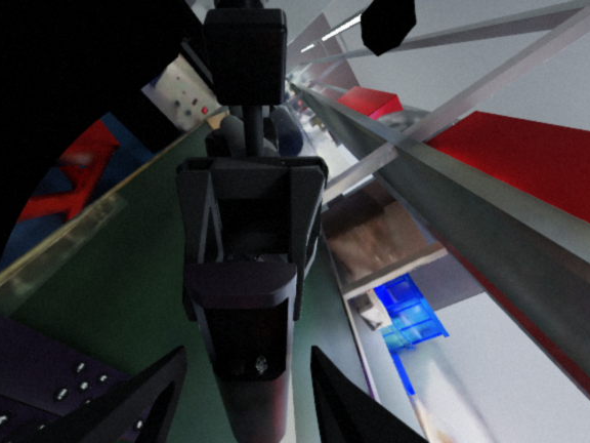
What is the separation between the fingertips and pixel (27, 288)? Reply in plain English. About 24.1 cm straight-line.
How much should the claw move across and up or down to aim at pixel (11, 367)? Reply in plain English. Correction is 18.5 cm to the left and 5.5 cm down.
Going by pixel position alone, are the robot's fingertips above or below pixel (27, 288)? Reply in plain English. The robot's fingertips appear below pixel (27, 288) in the photo.
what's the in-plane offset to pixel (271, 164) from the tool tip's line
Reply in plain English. 1.2 cm to the right and 9.5 cm up, roughly.
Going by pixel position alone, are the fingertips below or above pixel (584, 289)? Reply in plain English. In the image, the fingertips are below pixel (584, 289).
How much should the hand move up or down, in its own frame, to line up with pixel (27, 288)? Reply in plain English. For the arm to point straight at pixel (27, 288), its up/down shift in the gripper's frame is 1.8 cm down.
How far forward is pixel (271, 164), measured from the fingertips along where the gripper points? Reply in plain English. Approx. 6.0 cm.
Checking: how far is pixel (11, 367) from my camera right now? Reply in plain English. Roughly 17.6 cm from the viewpoint.
